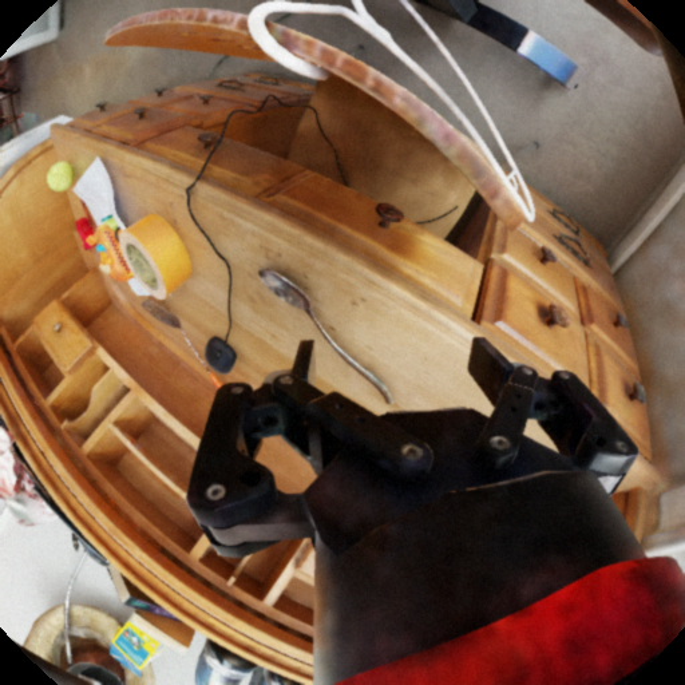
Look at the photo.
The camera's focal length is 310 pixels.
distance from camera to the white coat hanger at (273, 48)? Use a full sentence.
The camera is separated from the white coat hanger at (273, 48) by 3.3 in.
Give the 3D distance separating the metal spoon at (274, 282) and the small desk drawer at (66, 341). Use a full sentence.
Measured in 3D, the distance from the metal spoon at (274, 282) to the small desk drawer at (66, 341) is 21.1 in.
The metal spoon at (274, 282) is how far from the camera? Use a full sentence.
In camera coordinates, the metal spoon at (274, 282) has a depth of 12.0 in.
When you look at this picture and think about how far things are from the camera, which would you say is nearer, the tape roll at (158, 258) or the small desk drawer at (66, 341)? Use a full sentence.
In the comparison between the tape roll at (158, 258) and the small desk drawer at (66, 341), the closer to the camera is the tape roll.
